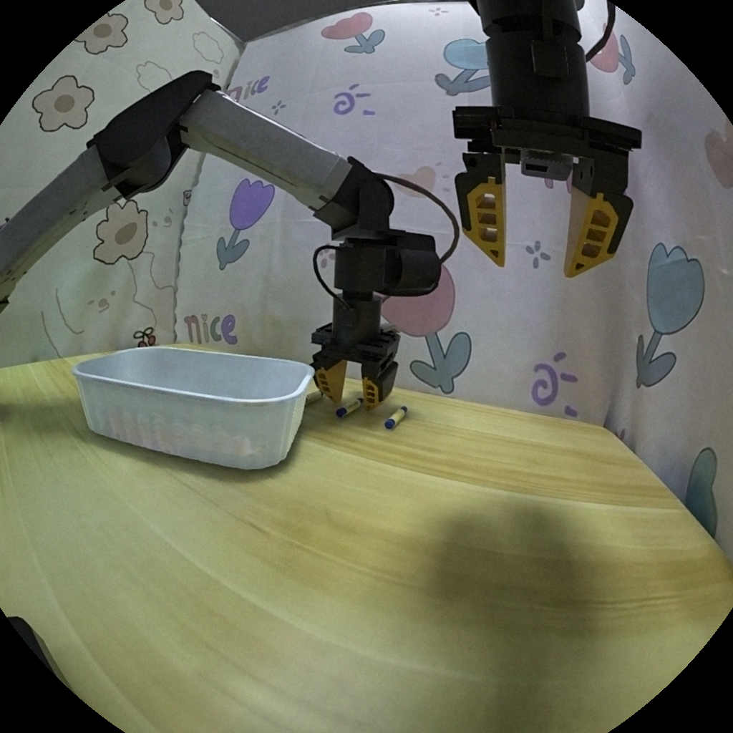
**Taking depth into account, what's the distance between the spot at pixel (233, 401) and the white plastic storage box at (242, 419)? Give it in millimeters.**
Straight line: 15 mm.

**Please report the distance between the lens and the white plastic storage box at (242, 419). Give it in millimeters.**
It's about 197 mm away.

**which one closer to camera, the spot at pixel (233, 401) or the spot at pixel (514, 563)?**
The spot at pixel (514, 563) is closest.

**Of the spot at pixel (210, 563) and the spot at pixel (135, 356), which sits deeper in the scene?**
The spot at pixel (135, 356) lies farther out.

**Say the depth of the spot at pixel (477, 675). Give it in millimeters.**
The spot at pixel (477, 675) sits about 70 mm away.

